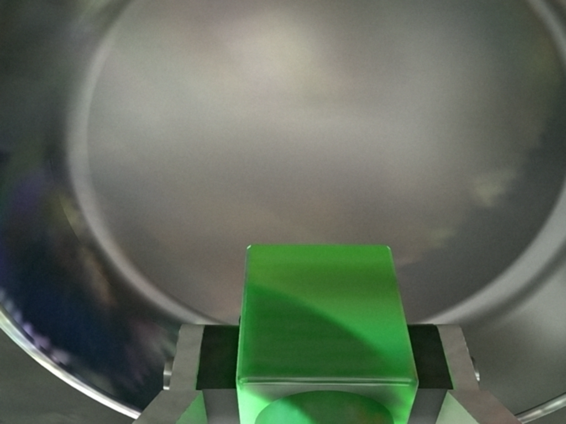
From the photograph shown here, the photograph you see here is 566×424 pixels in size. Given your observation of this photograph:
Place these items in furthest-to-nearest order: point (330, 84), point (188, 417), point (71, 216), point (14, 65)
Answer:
point (71, 216) > point (330, 84) > point (14, 65) > point (188, 417)

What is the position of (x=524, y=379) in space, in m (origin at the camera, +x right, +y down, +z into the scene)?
(0.096, 0.066, 0.217)

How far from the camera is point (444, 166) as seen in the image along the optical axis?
18.3 centimetres

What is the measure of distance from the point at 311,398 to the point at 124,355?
0.470ft

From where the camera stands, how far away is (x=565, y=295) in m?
0.206

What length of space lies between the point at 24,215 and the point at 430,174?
134 millimetres

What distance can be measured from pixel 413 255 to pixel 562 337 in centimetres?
6.5

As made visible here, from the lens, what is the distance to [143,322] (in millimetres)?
224

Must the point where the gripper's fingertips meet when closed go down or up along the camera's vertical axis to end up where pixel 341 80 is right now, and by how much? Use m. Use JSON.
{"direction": "up", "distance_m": 0.068}

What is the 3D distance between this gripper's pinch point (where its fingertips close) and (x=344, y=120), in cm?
7.6

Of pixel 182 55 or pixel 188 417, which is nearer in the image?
pixel 188 417

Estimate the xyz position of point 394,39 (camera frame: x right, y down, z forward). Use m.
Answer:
(0.032, -0.049, 0.155)

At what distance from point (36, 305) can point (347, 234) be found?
0.113 metres

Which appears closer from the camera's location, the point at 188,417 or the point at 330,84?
the point at 188,417

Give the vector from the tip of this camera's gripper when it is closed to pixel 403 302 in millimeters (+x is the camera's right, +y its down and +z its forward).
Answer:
(42, 9, 103)

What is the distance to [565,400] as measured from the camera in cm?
20.7

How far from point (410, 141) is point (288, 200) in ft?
0.151

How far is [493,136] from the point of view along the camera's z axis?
0.175 m

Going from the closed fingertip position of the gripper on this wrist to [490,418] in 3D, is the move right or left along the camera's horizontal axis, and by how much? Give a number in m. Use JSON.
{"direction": "right", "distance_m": 0.029}

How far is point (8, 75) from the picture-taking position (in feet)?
0.470

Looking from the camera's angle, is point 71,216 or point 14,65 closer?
point 14,65

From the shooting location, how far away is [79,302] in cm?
20.5

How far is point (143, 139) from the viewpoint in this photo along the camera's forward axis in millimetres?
176

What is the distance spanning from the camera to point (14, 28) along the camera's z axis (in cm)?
13.2

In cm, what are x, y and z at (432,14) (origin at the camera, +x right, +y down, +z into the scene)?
(4.1, -5.4, 15.0)

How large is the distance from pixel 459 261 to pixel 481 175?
0.134ft

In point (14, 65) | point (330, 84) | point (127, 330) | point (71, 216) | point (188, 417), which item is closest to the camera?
point (188, 417)
